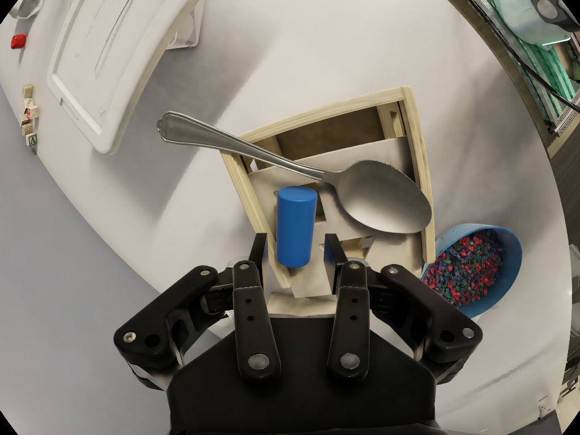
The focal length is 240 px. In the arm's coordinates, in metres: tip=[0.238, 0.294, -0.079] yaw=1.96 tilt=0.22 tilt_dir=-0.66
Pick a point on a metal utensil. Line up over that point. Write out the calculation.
Metal utensil: at (376, 188)
Where the gripper would land: (299, 235)
Offset right in the image: about 0.054 m
Offset up in the image: about 0.031 m
Image right, in the arm's axes = (cos(yaw), sin(yaw)) = (cos(1.96), sin(1.96)) = (-0.379, 0.925)
Image up, in the arm's axes = (-sin(yaw), cos(yaw)) = (-0.925, -0.379)
Move = offset right * image right + offset up * image up = 0.054 * (-0.379, 0.925) + 0.031 * (-0.925, -0.379) = (-0.049, 0.038) m
Target = tip + move = (0.238, 0.294) + (-0.049, 0.038) = (0.189, 0.332) m
Length of the move = sqrt((-0.049)^2 + 0.038^2) = 0.062 m
Lined up before the move (within 0.02 m)? 0.062 >= 0.02, so no
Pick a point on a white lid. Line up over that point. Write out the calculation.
White lid: at (81, 72)
Where the gripper would land: (299, 235)
Offset right in the image: about -0.262 m
Offset up in the image: about 0.164 m
Image right, in the arm's axes = (cos(yaw), sin(yaw)) = (cos(1.96), sin(1.96)) = (-0.379, 0.925)
Image up, in the arm's axes = (-sin(yaw), cos(yaw)) = (-0.925, -0.379)
Move = offset right * image right + offset up * image up = -0.262 * (-0.379, 0.925) + 0.164 * (-0.925, -0.379) = (-0.052, -0.305) m
Target = tip + move = (0.238, 0.294) + (-0.052, -0.305) = (0.186, -0.011) m
Length of the move = sqrt((-0.052)^2 + (-0.305)^2) = 0.309 m
Lined up before the move (within 0.02 m)? 0.309 >= 0.02, so no
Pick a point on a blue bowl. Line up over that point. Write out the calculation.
Blue bowl: at (472, 310)
Where the gripper would land: (299, 235)
Offset right in the image: about 0.277 m
Offset up in the image: about -0.178 m
Image right, in the arm's axes = (cos(yaw), sin(yaw)) = (cos(1.96), sin(1.96)) = (-0.379, 0.925)
Image up, in the arm's axes = (-sin(yaw), cos(yaw)) = (-0.925, -0.379)
Move = offset right * image right + offset up * image up = 0.277 * (-0.379, 0.925) + (-0.178) * (-0.925, -0.379) = (0.060, 0.324) m
Target = tip + move = (0.238, 0.294) + (0.060, 0.324) = (0.298, 0.618) m
Length of the move = sqrt(0.060^2 + 0.324^2) = 0.330 m
Lined up before the move (within 0.02 m)? 0.330 >= 0.02, so no
